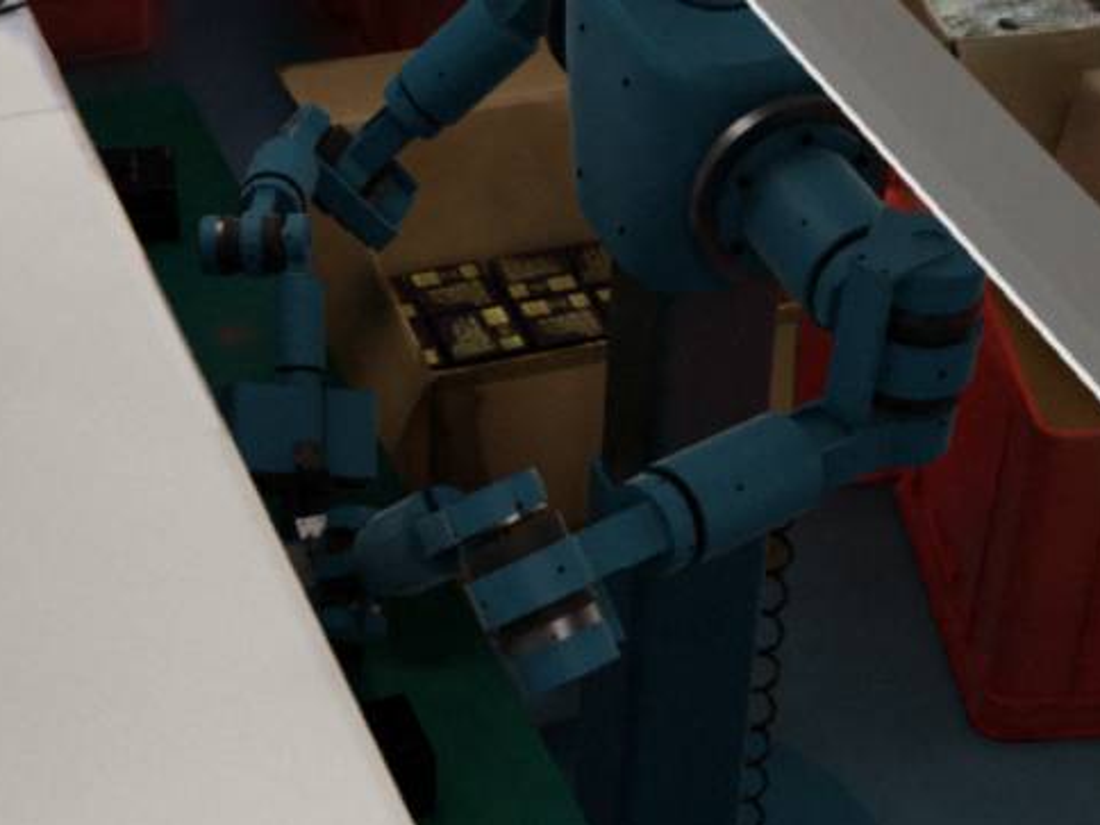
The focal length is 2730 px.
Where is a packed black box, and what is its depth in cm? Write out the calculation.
Location: (437, 289)
Opposite edges: (418, 294), (488, 283)
Size in the image = √((488 - 418)² + (294 - 283)²) = 71 px
True size ≈ 8.7 cm
Distance = focal length · true size / size in the image = 2730 · 8.7 / 71 = 334.5 cm
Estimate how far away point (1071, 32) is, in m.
3.498
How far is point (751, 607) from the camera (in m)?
2.686
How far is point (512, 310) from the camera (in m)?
3.288
